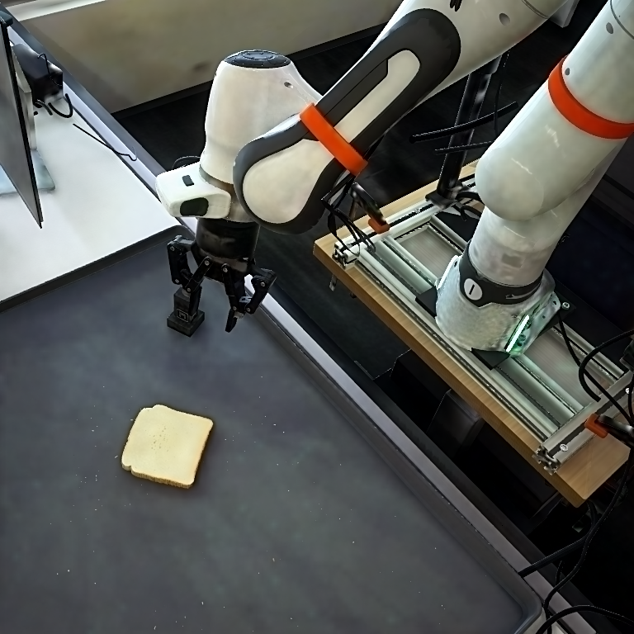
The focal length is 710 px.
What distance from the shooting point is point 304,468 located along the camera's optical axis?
97.1 cm

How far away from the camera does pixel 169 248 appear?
892 mm

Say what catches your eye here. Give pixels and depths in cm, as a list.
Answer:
- black cables (546, 624): 86.6 cm
- bread slice (153, 438): 95.5 cm

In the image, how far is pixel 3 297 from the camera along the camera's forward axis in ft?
3.572

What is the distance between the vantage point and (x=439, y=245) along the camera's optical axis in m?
1.310

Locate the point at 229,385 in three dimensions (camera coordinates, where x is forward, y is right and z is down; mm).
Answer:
(1039, -128, 100)

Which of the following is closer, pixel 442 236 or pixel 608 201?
pixel 608 201

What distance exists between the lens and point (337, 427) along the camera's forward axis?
1020 mm

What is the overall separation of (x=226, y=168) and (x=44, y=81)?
771mm

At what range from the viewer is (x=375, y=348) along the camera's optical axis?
2.076 meters

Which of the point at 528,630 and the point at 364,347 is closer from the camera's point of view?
the point at 528,630

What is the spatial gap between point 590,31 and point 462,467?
1.164 metres

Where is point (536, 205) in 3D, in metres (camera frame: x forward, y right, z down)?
(0.816, 0.251, -0.128)

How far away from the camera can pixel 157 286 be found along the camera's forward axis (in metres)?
1.140

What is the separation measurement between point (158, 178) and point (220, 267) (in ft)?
0.448

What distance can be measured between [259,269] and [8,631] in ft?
1.638

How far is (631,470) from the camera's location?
105.3 centimetres

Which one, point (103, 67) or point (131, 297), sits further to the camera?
point (103, 67)
